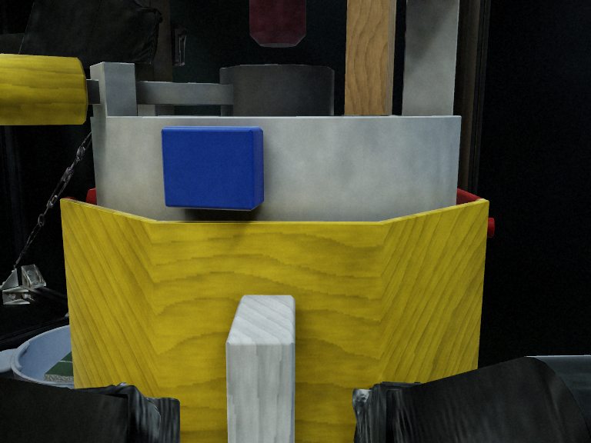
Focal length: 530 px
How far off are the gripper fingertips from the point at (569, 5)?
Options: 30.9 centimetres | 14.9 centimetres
30.9 centimetres
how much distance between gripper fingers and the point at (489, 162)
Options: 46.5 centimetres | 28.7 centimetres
28.7 centimetres
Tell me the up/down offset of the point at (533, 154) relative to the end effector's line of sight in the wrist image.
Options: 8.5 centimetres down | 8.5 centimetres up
8.5 centimetres up
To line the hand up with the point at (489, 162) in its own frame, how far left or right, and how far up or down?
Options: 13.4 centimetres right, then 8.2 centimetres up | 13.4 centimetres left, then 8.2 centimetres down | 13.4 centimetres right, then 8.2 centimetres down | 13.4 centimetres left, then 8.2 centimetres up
13.4 centimetres right, then 8.2 centimetres up
